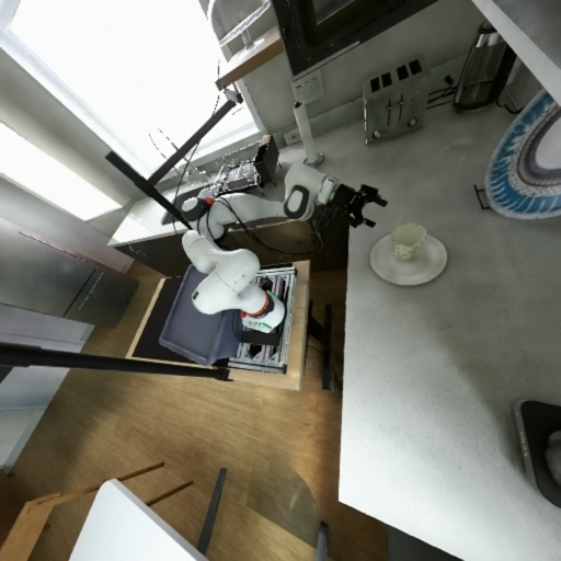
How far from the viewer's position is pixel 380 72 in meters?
0.961

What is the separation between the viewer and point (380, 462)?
0.483 meters

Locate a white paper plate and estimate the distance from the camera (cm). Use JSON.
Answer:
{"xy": [401, 272], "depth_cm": 67.2}

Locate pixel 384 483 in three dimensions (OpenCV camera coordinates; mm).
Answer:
(252, 495, 465)

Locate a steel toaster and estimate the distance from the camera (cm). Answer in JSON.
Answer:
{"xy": [408, 79], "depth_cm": 83.6}

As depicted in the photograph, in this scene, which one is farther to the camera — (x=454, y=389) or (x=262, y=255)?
(x=262, y=255)

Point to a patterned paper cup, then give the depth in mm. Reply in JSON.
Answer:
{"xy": [403, 241], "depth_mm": 682}

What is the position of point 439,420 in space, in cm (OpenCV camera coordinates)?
(39.7, 34.8, 47.5)

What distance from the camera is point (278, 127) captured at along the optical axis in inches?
52.24

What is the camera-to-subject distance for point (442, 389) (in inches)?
19.60

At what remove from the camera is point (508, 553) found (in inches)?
14.19

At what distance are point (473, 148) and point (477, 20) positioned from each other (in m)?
0.580

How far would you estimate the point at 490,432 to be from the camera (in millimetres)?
434

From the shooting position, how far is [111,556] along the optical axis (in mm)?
798

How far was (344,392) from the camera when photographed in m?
0.582

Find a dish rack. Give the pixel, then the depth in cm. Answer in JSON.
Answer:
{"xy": [243, 182], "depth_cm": 118.7}

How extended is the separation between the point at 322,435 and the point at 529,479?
3.729 feet

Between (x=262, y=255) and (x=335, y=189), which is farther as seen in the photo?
(x=262, y=255)

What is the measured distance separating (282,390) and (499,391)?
1.330m

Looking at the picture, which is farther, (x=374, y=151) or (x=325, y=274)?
(x=325, y=274)

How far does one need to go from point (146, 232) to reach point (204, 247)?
151.5 cm
